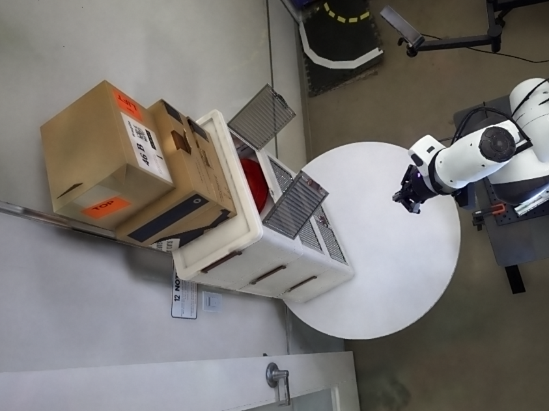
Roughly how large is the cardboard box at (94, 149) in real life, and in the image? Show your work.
Actual span ≈ 30.2 cm
Edge pixels: (67, 106), (135, 213)
Span in the image = √((135 - 67)² + (213 - 106)²) = 127 px
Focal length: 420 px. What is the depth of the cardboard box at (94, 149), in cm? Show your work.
Depth = focal length · actual span / span in the image = 420 · 30.2 / 127 = 99.9 cm
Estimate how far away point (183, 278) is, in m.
1.197
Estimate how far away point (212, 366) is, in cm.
130.4
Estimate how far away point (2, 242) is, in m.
0.947
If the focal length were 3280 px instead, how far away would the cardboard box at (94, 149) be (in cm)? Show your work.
Depth = focal length · actual span / span in the image = 3280 · 30.2 / 127 = 780.0 cm
